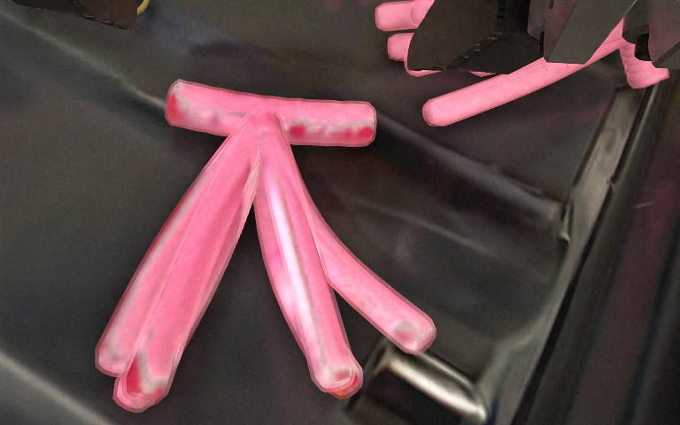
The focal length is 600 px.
Prompt: Along the viewing direction, how far away is the pink tassel @ (309, 281)?
1) 6.2 centimeters
2) 23.2 centimeters
3) 12.0 centimeters
Response: 3

Prompt: what depth is the point at (237, 0) at
1) 20.7 centimeters
2) 77.0 centimeters
3) 10.7 centimeters
4) 39.9 centimeters
Response: 1

Prompt: Distance, the point at (191, 400) to the pink tassel @ (309, 281)?
1) 0.4 centimeters
2) 1.6 centimeters
3) 3.5 centimeters
4) 0.8 centimeters
Response: 3

